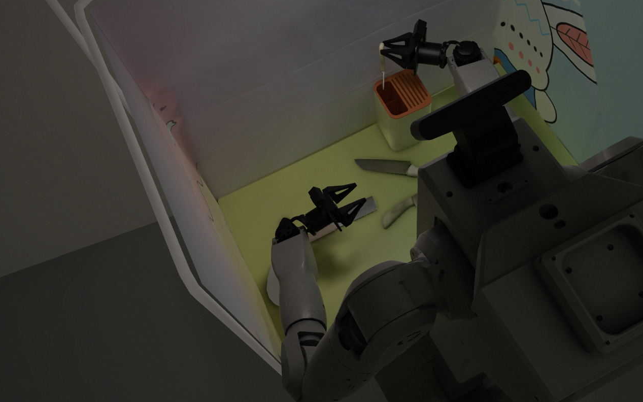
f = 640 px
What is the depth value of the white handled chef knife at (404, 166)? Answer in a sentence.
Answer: It's roughly 1.98 meters from the lens.
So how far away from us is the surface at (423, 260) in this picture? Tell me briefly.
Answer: Around 0.96 meters.
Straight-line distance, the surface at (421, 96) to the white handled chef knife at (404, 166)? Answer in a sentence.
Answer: It comes to 0.23 meters.
